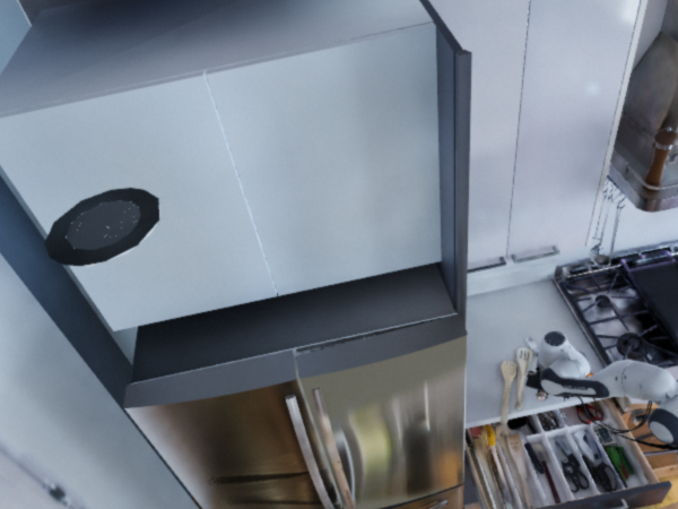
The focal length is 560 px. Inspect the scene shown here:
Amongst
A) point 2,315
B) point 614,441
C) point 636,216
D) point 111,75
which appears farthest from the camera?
point 636,216

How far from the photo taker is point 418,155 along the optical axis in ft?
4.37

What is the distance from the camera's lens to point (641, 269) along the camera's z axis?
99.44 inches

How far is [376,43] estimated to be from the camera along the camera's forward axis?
3.718 feet

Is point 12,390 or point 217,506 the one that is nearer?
point 12,390

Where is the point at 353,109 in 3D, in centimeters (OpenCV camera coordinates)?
(3.1, -31.5, 122.4)

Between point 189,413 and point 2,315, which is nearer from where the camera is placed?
point 189,413

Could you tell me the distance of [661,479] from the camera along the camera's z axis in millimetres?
2800

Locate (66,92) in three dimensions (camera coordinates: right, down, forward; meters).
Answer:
(-0.560, -0.333, 1.154)

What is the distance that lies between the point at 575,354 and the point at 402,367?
2.520 ft

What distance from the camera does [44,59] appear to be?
1.30 metres

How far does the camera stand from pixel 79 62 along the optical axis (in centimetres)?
125.6

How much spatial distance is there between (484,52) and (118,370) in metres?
1.98

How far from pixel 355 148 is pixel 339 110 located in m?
0.11

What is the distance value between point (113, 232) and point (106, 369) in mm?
1881

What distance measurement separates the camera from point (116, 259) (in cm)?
140.4

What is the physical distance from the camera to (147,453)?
2.32 m
